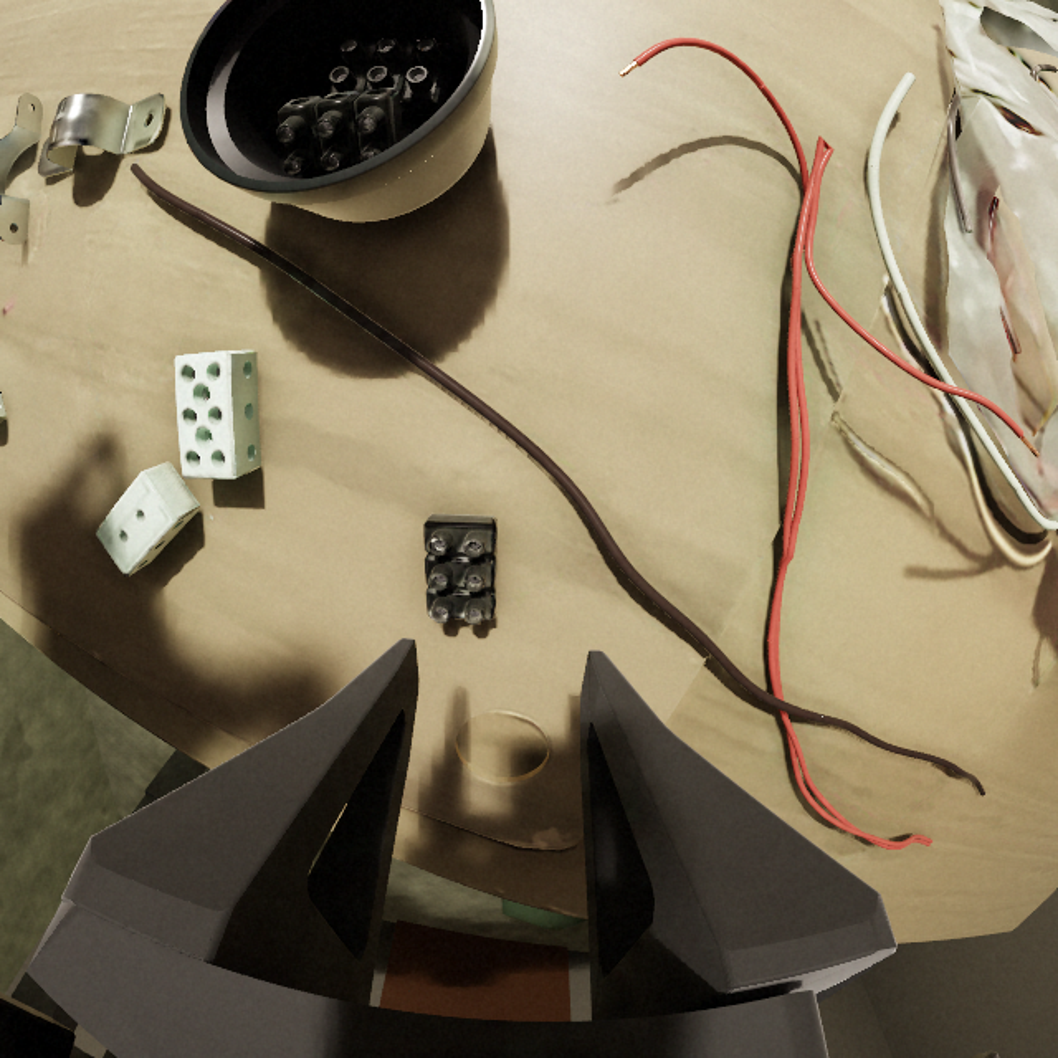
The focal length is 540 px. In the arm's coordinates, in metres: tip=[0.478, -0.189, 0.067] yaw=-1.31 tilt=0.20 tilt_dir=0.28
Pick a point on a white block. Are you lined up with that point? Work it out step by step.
White block: at (223, 410)
Where the gripper would land: (511, 561)
Error right in the picture ~ -0.085 m
Error up in the picture ~ 0.046 m
Picture right, in the arm's axes = (cos(yaw), sin(yaw)) = (cos(-1.31), sin(-1.31)) = (0.258, -0.966)
Picture up, in the arm's axes = (-sin(yaw), cos(yaw)) = (0.966, 0.258)
Move = error right * picture right + error up * picture up = -0.085 * (0.258, -0.966) + 0.046 * (0.966, 0.258) = (0.023, 0.094) m
Target = tip + move = (0.478, -0.189) + (0.023, 0.094) = (0.501, -0.095) m
Distance to move = sqrt(0.023**2 + 0.094**2) = 0.097 m
Lined up (within 0.02 m)? 0.097 >= 0.02, so no
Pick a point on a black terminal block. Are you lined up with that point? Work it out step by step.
Black terminal block: at (468, 539)
Where the gripper would land: (511, 561)
Error right in the picture ~ -0.012 m
Error up in the picture ~ 0.013 m
Picture right, in the arm's axes = (cos(yaw), sin(yaw)) = (cos(-1.31), sin(-1.31)) = (0.258, -0.966)
Picture up, in the arm's axes = (-sin(yaw), cos(yaw)) = (0.966, 0.258)
Move = error right * picture right + error up * picture up = -0.012 * (0.258, -0.966) + 0.013 * (0.966, 0.258) = (0.009, 0.015) m
Target = tip + move = (0.478, -0.189) + (0.009, 0.015) = (0.487, -0.174) m
Distance to move = sqrt(0.009**2 + 0.015**2) = 0.017 m
Lined up (within 0.02 m)? 0.017 < 0.02, so yes
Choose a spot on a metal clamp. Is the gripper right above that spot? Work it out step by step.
Metal clamp: at (103, 126)
Where the gripper would land: (511, 561)
Error right in the picture ~ -0.150 m
Error up in the picture ~ 0.152 m
Picture right, in the arm's axes = (cos(yaw), sin(yaw)) = (cos(-1.31), sin(-1.31)) = (0.258, -0.966)
Picture up, in the arm's axes = (-sin(yaw), cos(yaw)) = (0.966, 0.258)
Move = error right * picture right + error up * picture up = -0.150 * (0.258, -0.966) + 0.152 * (0.966, 0.258) = (0.108, 0.184) m
Target = tip + move = (0.478, -0.189) + (0.108, 0.184) = (0.586, -0.005) m
Distance to move = sqrt(0.108**2 + 0.184**2) = 0.213 m
Lined up (within 0.02 m)? 0.213 >= 0.02, so no
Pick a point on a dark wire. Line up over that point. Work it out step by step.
Dark wire: at (303, 280)
Where the gripper would land: (511, 561)
Error right in the picture ~ -0.064 m
Error up in the picture ~ 0.084 m
Picture right, in the arm's axes = (cos(yaw), sin(yaw)) = (cos(-1.31), sin(-1.31)) = (0.258, -0.966)
Picture up, in the arm's axes = (-sin(yaw), cos(yaw)) = (0.966, 0.258)
Move = error right * picture right + error up * picture up = -0.064 * (0.258, -0.966) + 0.084 * (0.966, 0.258) = (0.065, 0.083) m
Target = tip + move = (0.478, -0.189) + (0.065, 0.083) = (0.543, -0.106) m
Distance to move = sqrt(0.065**2 + 0.083**2) = 0.105 m
Lined up before moving (within 0.02 m)? 0.105 >= 0.02, so no
